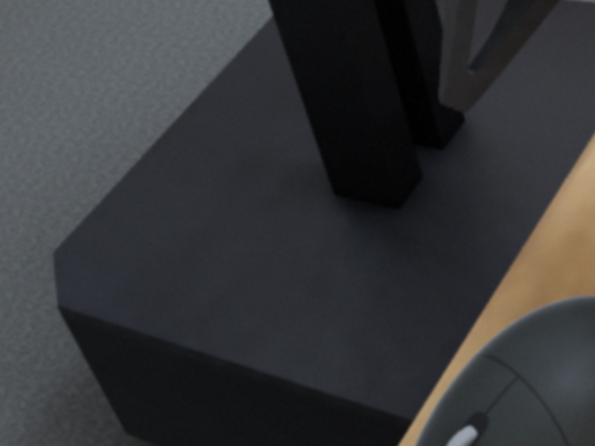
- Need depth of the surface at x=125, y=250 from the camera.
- ~1.46 m
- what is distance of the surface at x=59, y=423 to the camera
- ~1.66 m
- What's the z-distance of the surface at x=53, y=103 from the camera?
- ~2.18 m
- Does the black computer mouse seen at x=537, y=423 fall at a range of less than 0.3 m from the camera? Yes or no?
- no
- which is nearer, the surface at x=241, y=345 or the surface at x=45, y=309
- the surface at x=241, y=345
